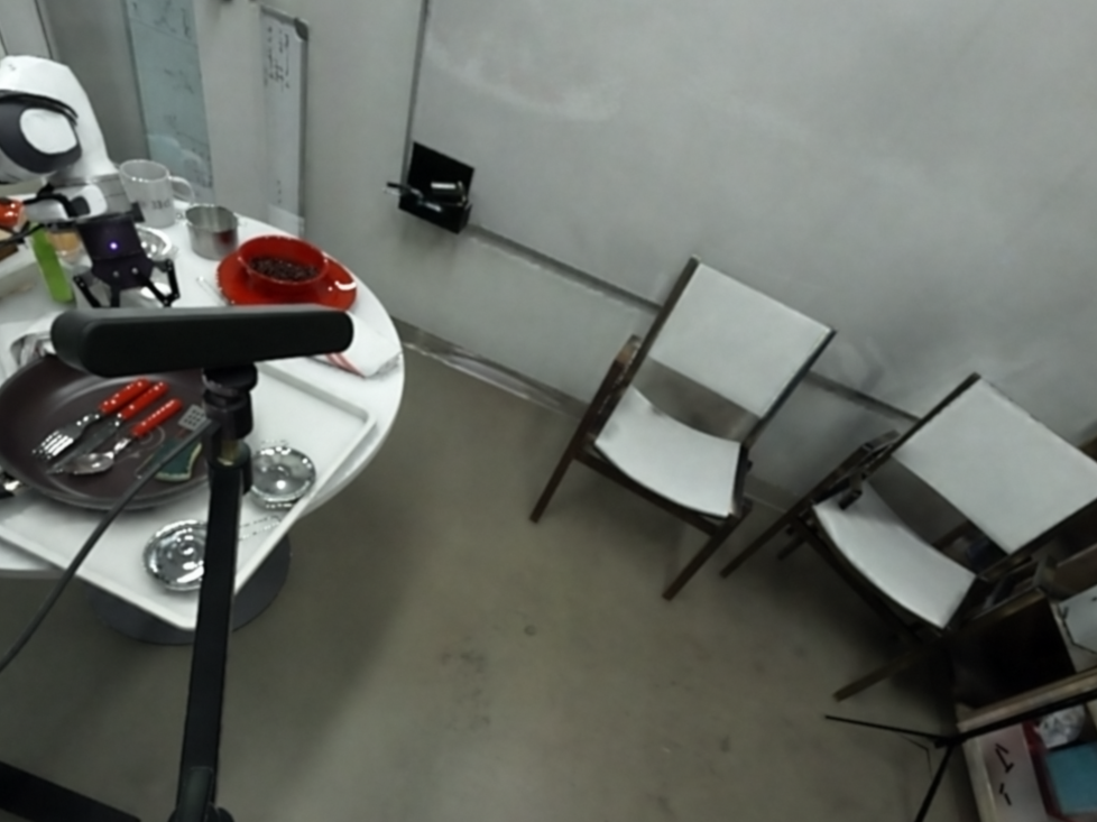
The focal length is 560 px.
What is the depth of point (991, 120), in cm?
129.4
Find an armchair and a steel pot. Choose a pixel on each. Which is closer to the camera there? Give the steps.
Armchair: pixel (766, 343), depth ≈ 167.1 cm
Steel pot: pixel (220, 227), depth ≈ 115.3 cm
Depths: 115.3 < 167.1
Closer: steel pot
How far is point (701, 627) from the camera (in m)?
1.802
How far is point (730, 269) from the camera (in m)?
1.688
